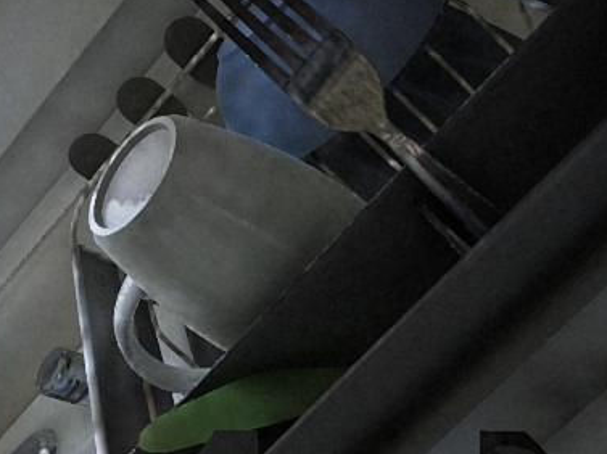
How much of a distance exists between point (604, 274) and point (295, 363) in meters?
0.115

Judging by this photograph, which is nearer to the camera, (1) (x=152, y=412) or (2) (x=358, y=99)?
(2) (x=358, y=99)

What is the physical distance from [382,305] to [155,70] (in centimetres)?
39.8

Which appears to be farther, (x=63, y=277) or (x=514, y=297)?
(x=63, y=277)

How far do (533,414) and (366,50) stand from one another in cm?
20.3

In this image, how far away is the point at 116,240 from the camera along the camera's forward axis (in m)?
0.227

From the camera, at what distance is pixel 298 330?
229mm

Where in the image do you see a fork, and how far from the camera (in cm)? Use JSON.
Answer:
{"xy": [345, 71], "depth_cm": 20.1}

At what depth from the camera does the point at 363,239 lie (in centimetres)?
21.7

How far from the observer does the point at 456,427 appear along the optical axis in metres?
0.201

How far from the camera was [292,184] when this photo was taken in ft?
0.805

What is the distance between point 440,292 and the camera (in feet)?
0.560

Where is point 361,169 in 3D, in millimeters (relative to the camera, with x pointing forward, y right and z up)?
(433, 41, 40)

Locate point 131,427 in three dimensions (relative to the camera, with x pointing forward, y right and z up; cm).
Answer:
(34.9, -9.6, -11.2)

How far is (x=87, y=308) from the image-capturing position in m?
0.411

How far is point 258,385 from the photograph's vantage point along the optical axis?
227 mm

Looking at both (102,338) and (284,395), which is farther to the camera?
(102,338)

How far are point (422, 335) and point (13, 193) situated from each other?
0.497 metres
